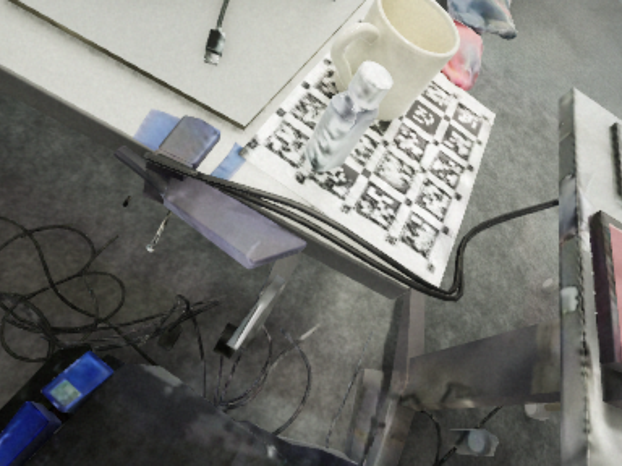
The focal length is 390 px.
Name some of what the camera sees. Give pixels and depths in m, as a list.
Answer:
- small bottle (337, 118): 0.291 m
- black cable (221, 36): 0.357 m

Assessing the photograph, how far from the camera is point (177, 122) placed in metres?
0.322

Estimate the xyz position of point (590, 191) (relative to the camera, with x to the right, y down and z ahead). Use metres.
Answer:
(0.376, -0.056, 0.491)

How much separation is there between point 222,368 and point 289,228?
740 mm

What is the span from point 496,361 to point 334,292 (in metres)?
0.557

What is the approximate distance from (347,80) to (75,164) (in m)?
0.926

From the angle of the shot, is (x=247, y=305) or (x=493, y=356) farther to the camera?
(x=247, y=305)

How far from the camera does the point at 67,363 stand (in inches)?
31.13

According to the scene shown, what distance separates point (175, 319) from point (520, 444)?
106.3cm

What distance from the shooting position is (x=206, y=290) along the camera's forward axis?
40.18 inches

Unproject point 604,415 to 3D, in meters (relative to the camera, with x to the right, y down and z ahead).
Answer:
(0.279, 0.173, 0.345)

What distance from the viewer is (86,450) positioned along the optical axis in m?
0.642

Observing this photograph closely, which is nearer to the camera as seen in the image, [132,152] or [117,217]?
[132,152]

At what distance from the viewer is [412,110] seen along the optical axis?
42.7cm

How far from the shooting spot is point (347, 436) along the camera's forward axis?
3.198 feet

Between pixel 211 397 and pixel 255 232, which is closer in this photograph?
pixel 255 232

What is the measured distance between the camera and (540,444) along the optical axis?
1.149 m

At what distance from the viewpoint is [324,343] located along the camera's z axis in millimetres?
1061
